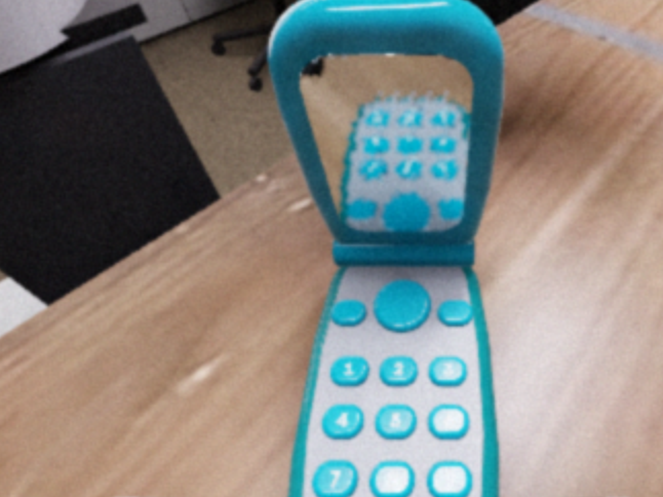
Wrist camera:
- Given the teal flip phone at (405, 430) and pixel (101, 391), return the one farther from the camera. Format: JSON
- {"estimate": "pixel (101, 391)"}
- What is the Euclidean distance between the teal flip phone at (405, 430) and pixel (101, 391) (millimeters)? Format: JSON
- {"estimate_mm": 93}
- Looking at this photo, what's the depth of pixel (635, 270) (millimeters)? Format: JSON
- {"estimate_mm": 133}
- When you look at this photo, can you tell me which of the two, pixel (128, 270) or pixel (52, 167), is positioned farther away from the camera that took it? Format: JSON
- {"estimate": "pixel (52, 167)"}
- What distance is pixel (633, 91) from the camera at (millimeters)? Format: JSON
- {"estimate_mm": 187}
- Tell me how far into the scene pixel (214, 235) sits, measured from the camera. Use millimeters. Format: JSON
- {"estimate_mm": 181}
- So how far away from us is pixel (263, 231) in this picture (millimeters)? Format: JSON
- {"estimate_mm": 177}
